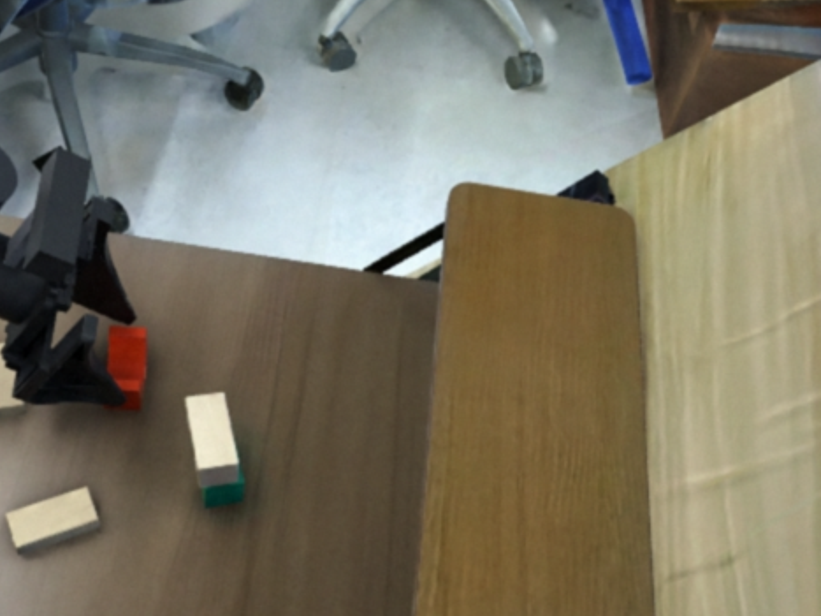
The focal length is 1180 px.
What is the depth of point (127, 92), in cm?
211.4
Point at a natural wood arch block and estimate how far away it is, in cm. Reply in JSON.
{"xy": [210, 440], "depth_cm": 84.9}
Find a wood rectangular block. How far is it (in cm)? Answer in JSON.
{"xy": [32, 528], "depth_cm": 84.2}
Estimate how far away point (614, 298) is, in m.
0.874
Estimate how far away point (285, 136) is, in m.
2.087
